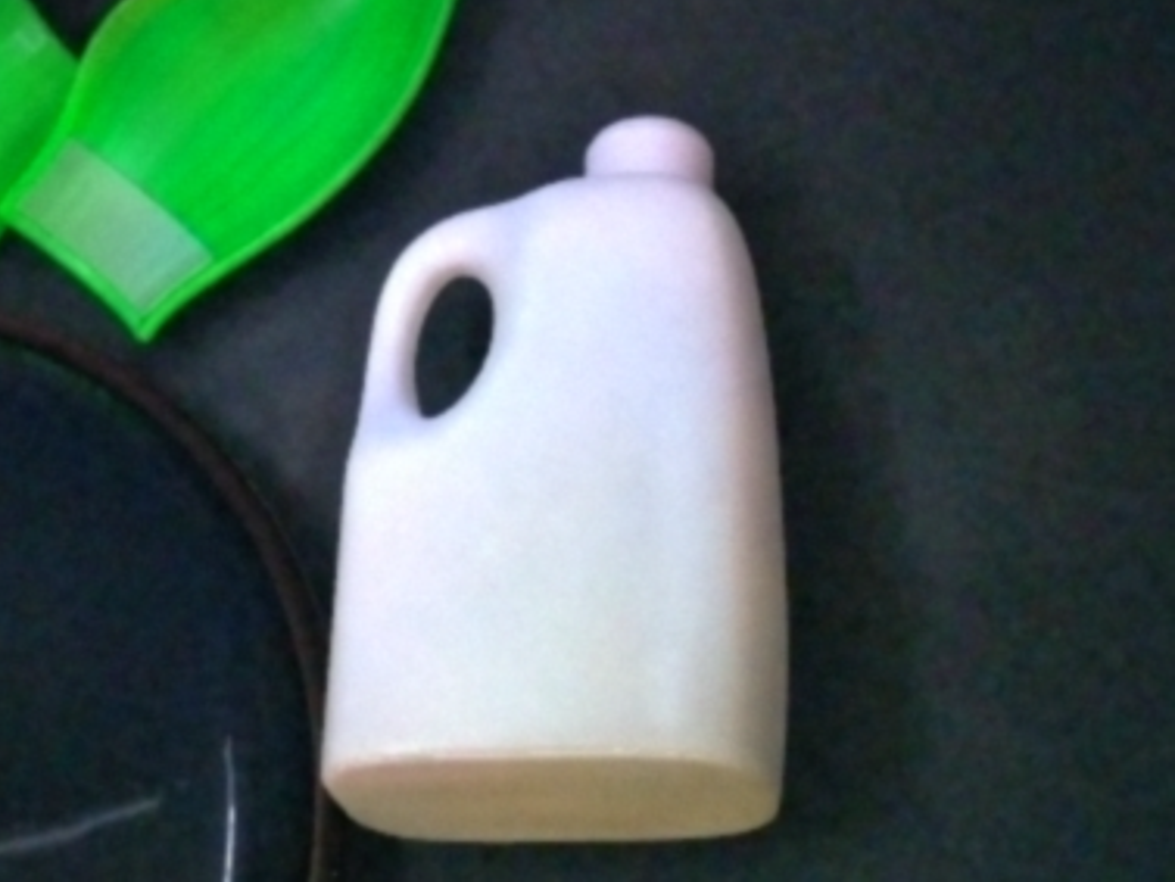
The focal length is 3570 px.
**Question:** From this photo, how wide is the white toy jug? Round it. Tell me briefly.
**Answer:** The real-world width of the white toy jug is close to 4 cm.

**Question:** How long is the white toy jug physically? Round it. Tell me briefly.
**Answer:** Physically, the white toy jug is about 6 cm in length.

